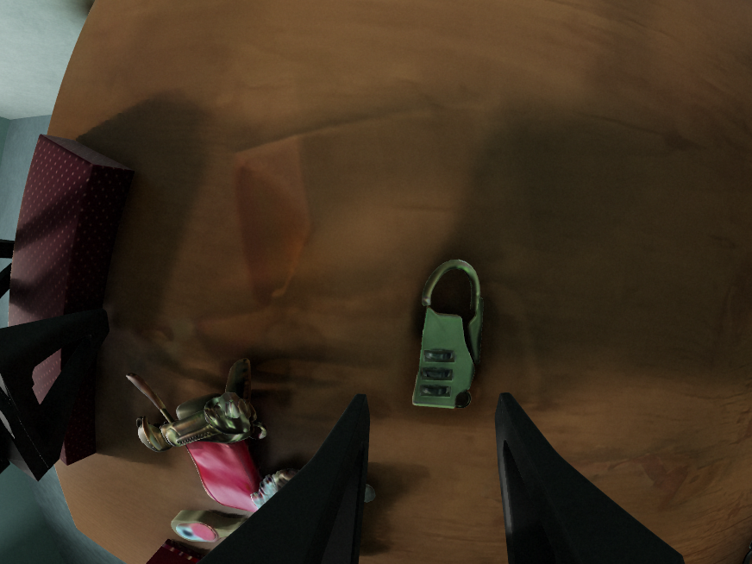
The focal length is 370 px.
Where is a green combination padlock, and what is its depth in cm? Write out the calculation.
Location: (438, 342)
Edge pixels: (422, 331), (481, 336)
Span in pixels = √((481 - 422)² + (336 - 331)²) = 59 px
Real span ≈ 2.1 cm
Distance from the camera = focal length · real span / span in pixels = 370 · 2.1 / 59 = 13.2 cm
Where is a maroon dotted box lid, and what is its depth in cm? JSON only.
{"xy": [59, 185], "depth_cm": 11.2}
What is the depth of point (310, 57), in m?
0.139
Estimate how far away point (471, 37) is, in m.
0.139
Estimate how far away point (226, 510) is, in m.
0.138
